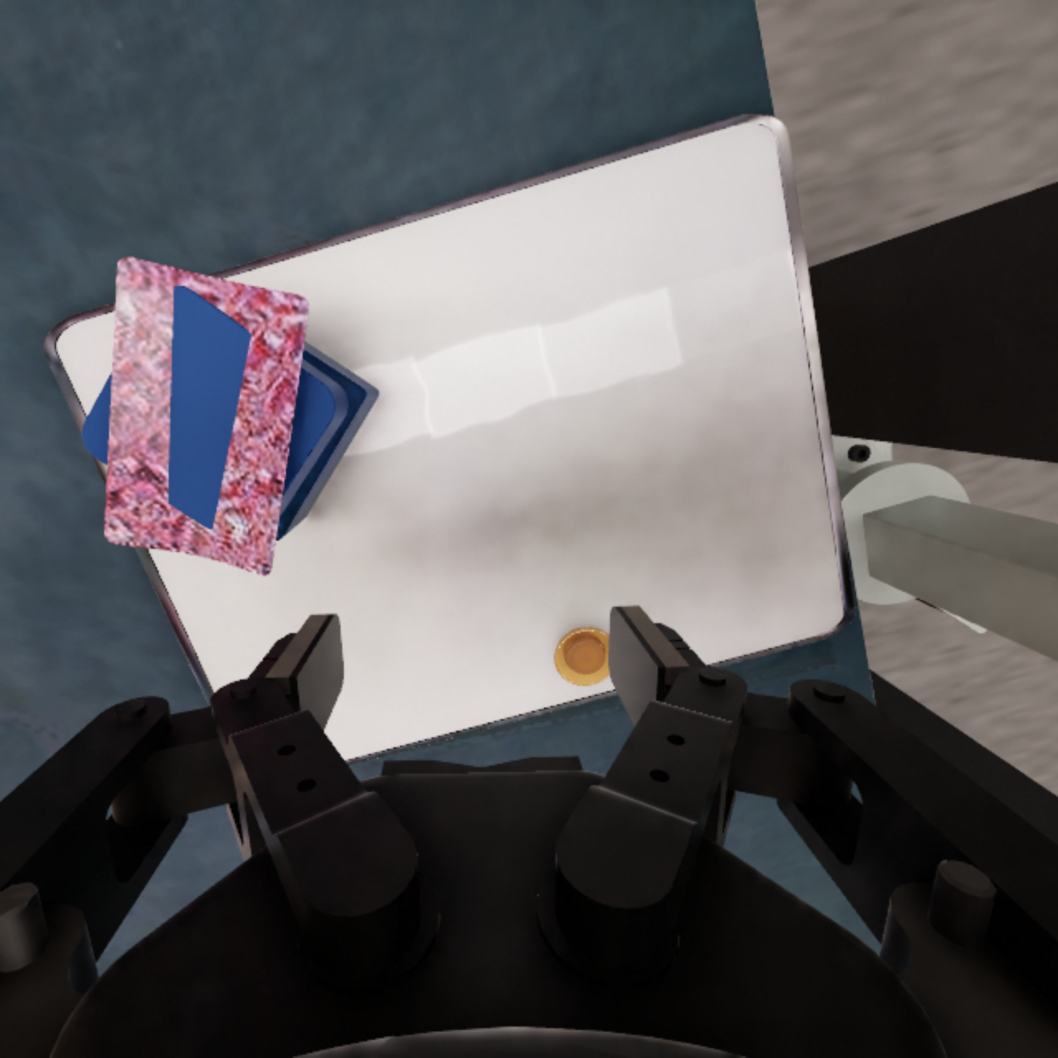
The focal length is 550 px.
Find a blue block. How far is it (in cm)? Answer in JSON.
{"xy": [212, 356], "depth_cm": 16.8}
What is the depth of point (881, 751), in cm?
8.3
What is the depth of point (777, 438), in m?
0.24
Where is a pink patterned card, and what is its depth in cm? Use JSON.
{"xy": [141, 518], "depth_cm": 17.8}
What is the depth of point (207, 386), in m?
0.17
